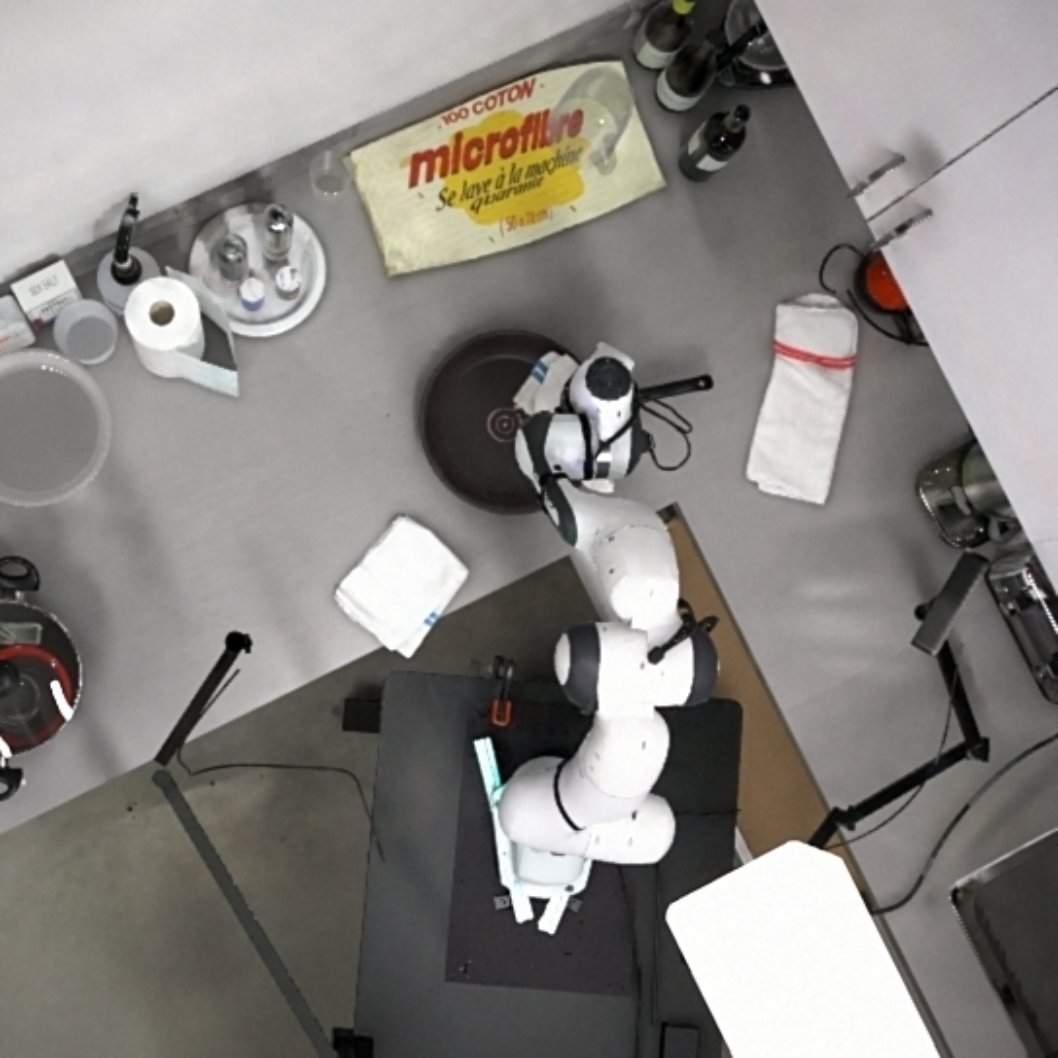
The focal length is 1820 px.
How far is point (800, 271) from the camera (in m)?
3.20
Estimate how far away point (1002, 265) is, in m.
2.37
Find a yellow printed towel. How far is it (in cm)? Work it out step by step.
Pixel: (481, 205)
Edge pixels: (478, 97), (531, 240)
Size in the image = sqrt((531 - 478)^2 + (240 - 97)^2) = 153 px
True size ≈ 26.4 cm
Depth = focal length * true size / size in the image = 1820 * 26.4 / 153 = 314.0 cm
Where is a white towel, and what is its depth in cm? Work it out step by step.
Pixel: (800, 417)
Edge pixels: (786, 495), (823, 295)
Size in the image = sqrt((823 - 786)^2 + (495 - 295)^2) = 203 px
True size ≈ 36.1 cm
Depth = focal length * true size / size in the image = 1820 * 36.1 / 203 = 323.7 cm
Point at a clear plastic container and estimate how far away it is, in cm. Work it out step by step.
Pixel: (34, 423)
Edge pixels: (31, 348), (31, 507)
Size in the image = 507 - 348 = 159 px
True size ≈ 25.9 cm
Depth = focal length * true size / size in the image = 1820 * 25.9 / 159 = 296.5 cm
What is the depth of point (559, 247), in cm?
316.3
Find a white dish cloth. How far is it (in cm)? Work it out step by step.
Pixel: (374, 590)
Edge pixels: (368, 629), (439, 538)
Size in the image = sqrt((439 - 368)^2 + (629 - 538)^2) = 115 px
True size ≈ 19.2 cm
Depth = focal length * true size / size in the image = 1820 * 19.2 / 115 = 303.9 cm
